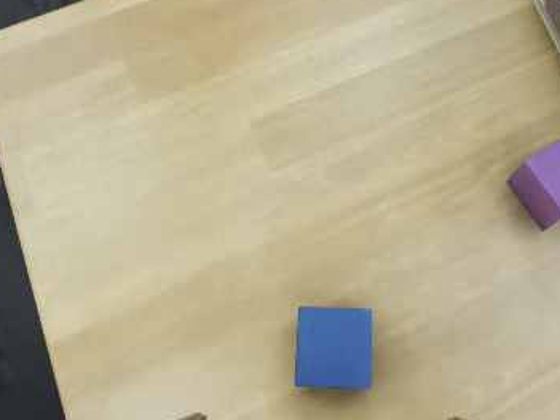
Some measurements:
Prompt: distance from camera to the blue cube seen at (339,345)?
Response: 7in.

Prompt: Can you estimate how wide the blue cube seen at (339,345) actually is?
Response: 1in.

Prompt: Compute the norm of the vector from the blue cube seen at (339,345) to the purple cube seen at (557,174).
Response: 4in.

